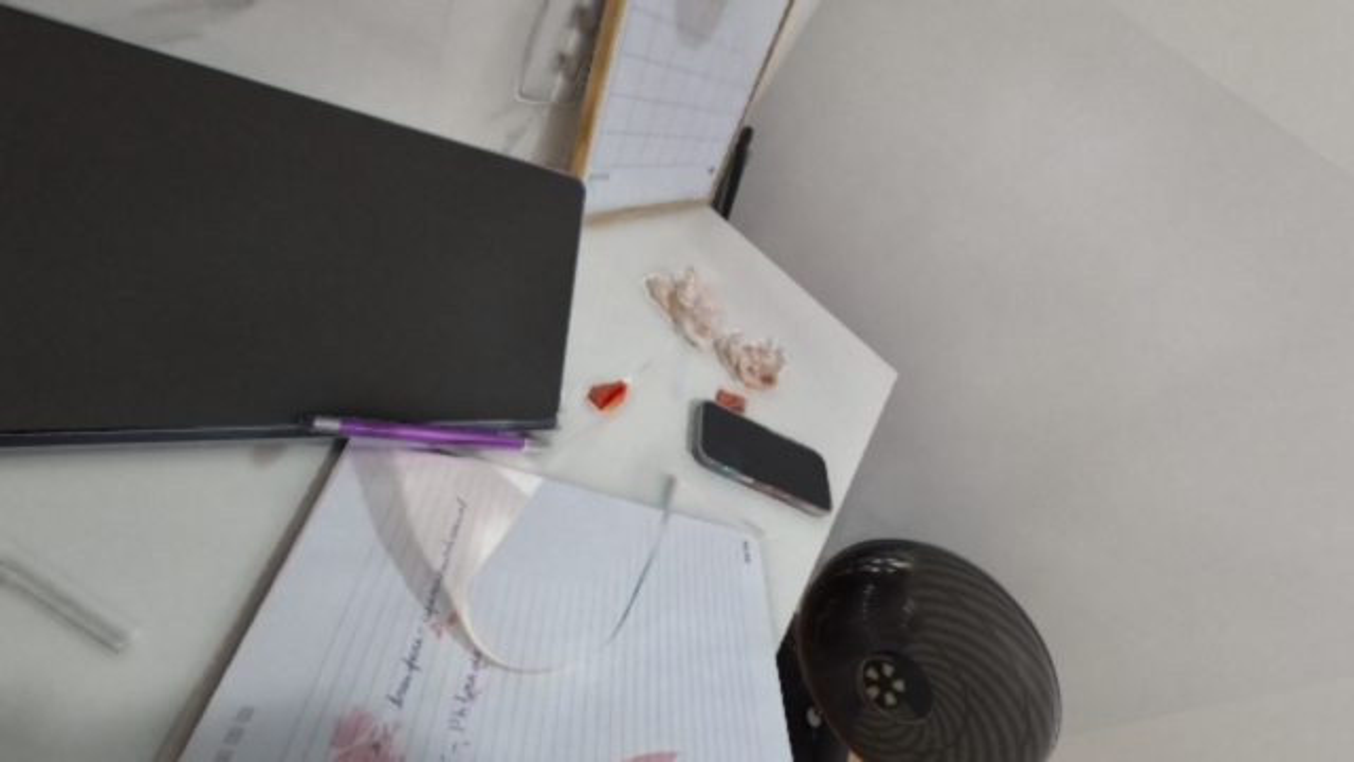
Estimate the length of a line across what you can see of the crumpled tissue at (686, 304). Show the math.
Physical size ≈ 10.3 cm
Opposite edges: (660, 273), (715, 338)
Size in pixels = √((715 − 660)² + (338 − 273)²) = 85 px
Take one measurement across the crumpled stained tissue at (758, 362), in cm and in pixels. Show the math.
Physical size ≈ 7.0 cm
Opposite edges: (723, 355), (784, 368)
Size in pixels = √((784 − 723)² + (368 − 355)²) = 62 px
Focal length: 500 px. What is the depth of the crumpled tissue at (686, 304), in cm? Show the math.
Depth = focal length × physical size ÷ size in pixels = 500 × 10.3 ÷ 85 = 60.6 cm
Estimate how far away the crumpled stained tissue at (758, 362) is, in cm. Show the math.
Depth = focal length × physical size ÷ size in pixels = 500 × 7.0 ÷ 62 = 56.5 cm
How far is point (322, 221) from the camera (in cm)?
25.8
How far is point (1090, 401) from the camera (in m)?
0.842
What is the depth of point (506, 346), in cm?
33.0
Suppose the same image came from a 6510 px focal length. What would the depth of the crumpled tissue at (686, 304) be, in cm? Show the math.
Depth = focal length × physical size ÷ size in pixels = 6510 × 10.3 ÷ 85 = 788.9 cm
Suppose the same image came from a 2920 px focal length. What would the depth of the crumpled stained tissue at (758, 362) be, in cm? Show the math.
Depth = focal length × physical size ÷ size in pixels = 2920 × 7.0 ÷ 62 = 329.7 cm
